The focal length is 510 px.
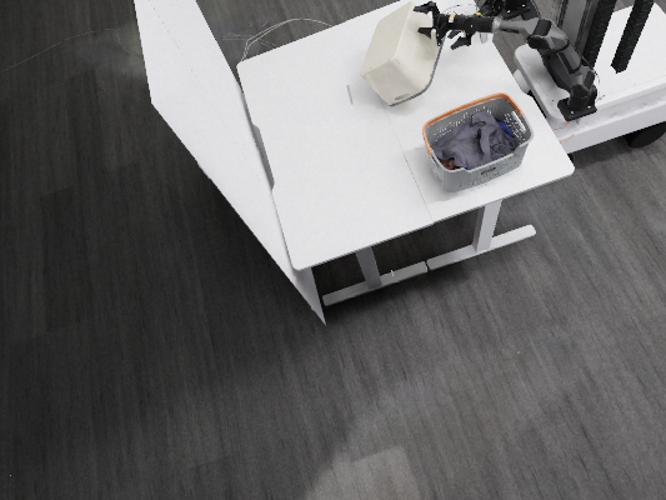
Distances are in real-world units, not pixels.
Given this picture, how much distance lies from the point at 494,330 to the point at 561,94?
116.8 centimetres

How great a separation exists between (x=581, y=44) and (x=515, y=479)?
6.280ft

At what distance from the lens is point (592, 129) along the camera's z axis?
2449 millimetres

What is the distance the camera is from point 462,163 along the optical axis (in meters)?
2.006

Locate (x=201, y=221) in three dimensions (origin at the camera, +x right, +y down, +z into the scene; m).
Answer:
(-0.817, -0.175, 3.140)

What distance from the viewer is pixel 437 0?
8.177 feet

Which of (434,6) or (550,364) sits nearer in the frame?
(434,6)

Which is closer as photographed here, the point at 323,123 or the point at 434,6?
the point at 434,6

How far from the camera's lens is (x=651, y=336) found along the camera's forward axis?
95.78 inches

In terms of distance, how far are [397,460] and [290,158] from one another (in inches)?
59.56

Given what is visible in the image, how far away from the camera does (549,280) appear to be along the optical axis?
262.0 centimetres

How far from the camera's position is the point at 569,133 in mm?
2453

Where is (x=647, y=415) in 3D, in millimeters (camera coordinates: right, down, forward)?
(1420, 747, 2311)

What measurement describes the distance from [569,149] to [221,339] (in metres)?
2.080

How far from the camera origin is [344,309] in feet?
9.050

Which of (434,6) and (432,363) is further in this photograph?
(432,363)

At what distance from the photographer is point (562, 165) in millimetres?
2043
